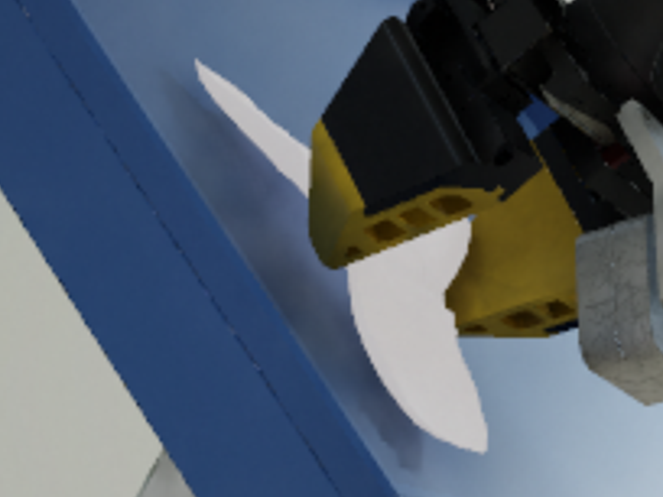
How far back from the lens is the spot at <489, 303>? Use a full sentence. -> In this image, the depth of the spot at <489, 303> is roughly 979 mm.
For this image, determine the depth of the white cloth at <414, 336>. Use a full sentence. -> In camera coordinates, the white cloth at <414, 336> has a depth of 953 mm.
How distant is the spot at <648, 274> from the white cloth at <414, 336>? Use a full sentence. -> Going straight from the white cloth at <414, 336> to the spot at <648, 274> covers 99 mm.
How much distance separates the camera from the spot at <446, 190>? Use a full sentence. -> The spot at <446, 190> sits 906 mm from the camera.
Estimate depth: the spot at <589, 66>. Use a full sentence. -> The spot at <589, 66> sits 918 mm from the camera.
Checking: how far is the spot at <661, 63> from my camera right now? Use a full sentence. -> Relative to the camera, the spot at <661, 63> sits at a depth of 889 mm.
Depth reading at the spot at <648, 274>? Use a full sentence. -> The spot at <648, 274> has a depth from the camera of 877 mm.
